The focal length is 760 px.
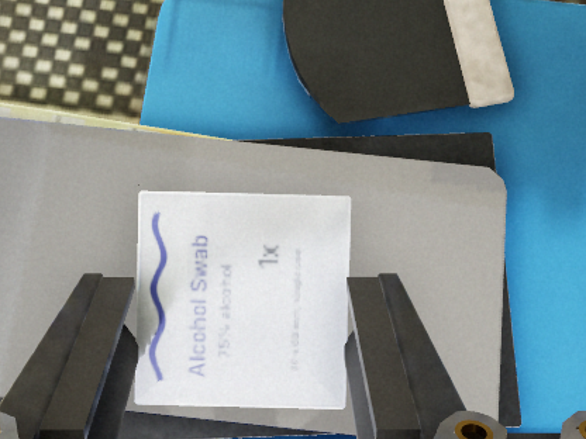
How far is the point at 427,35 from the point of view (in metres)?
0.216

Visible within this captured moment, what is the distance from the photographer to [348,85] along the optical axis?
212 mm

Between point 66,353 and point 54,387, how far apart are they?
1.0 centimetres

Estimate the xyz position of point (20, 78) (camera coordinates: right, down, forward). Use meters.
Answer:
(-0.080, -0.042, 0.218)

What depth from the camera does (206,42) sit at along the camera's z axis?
0.219m

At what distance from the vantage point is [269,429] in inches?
7.70

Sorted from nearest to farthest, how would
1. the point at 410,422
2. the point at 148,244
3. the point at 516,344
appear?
the point at 410,422
the point at 148,244
the point at 516,344

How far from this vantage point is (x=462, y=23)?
0.216m

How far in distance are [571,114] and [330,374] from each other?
0.336 feet

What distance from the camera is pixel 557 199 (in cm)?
21.3

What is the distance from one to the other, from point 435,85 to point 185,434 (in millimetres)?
116

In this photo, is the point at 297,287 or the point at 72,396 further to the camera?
the point at 297,287

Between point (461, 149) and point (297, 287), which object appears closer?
point (297, 287)

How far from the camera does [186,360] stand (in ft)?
0.604

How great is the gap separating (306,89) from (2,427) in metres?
0.126

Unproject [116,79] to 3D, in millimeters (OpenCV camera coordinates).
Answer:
(-52, -41, 219)

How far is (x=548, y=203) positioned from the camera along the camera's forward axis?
8.37 inches
